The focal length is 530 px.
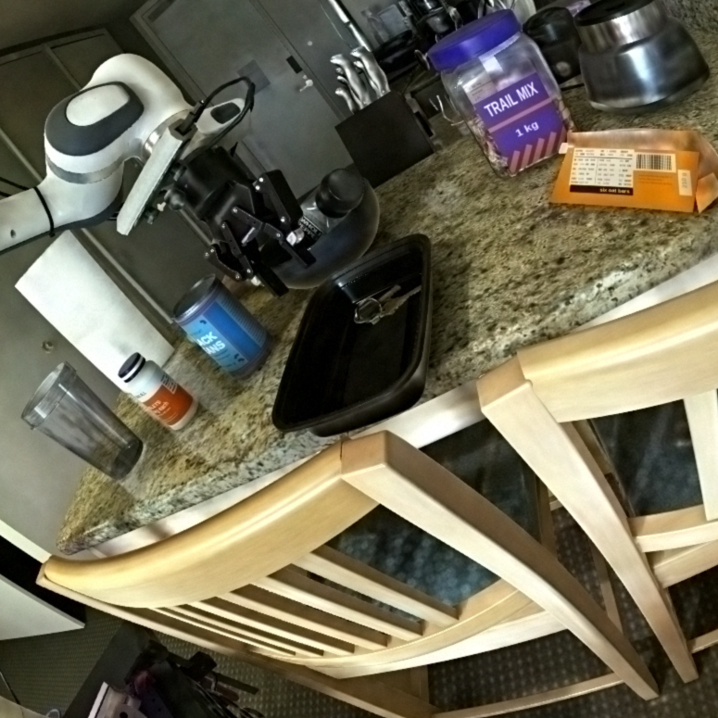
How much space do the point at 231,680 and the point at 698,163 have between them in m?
0.97

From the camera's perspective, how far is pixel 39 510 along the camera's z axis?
1.74m

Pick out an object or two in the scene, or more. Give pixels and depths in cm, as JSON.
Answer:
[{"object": "orange package", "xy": [596, 163], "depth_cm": 43.9}, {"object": "wooden chair", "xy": [387, 541], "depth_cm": 75.5}, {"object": "black tray", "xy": [330, 384], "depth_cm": 51.2}, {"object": "clear jar", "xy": [511, 130], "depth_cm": 53.1}, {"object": "white paper towel roll", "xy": [81, 312], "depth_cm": 78.0}]

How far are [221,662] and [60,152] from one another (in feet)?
5.68

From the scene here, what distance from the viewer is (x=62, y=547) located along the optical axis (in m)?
0.67

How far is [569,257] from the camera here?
42.3 cm

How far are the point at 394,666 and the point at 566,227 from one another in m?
0.66

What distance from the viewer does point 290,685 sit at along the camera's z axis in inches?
55.16

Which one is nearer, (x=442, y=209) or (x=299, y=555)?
(x=299, y=555)

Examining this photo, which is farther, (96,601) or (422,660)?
(422,660)

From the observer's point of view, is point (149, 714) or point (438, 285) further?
point (149, 714)

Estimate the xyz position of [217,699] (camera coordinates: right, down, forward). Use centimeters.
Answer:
(-22.1, 51.0, 66.3)

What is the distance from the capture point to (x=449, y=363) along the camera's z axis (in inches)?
17.06

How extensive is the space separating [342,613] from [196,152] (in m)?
0.49

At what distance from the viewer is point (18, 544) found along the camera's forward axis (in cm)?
167.8

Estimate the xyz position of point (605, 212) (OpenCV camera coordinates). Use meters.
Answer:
(0.223, -0.133, 0.432)

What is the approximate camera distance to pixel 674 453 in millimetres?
574

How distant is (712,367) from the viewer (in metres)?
0.23
